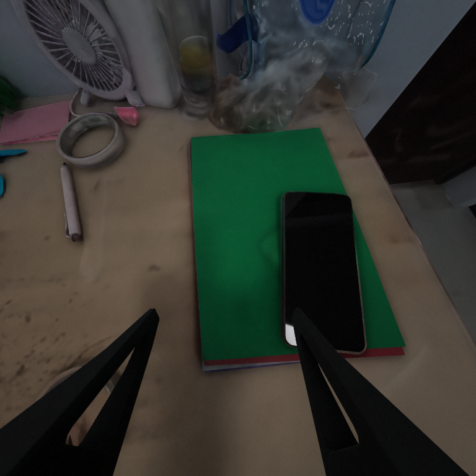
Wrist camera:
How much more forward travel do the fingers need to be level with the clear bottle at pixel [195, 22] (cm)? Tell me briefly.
The clear bottle at pixel [195, 22] is 22.0 centimeters ahead.
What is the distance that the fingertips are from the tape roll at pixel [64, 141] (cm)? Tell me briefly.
Looks like 35.2 centimeters.
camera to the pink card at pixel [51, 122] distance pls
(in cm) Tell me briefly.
Around 26.8 centimeters.
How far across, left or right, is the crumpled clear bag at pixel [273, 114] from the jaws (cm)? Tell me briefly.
It comes to 5.9 centimeters to the right.
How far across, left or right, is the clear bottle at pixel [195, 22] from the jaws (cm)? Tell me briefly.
4.0 centimeters to the left, more or less.
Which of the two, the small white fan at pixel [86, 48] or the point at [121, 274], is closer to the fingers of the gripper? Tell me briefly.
I'd say the point at [121, 274].
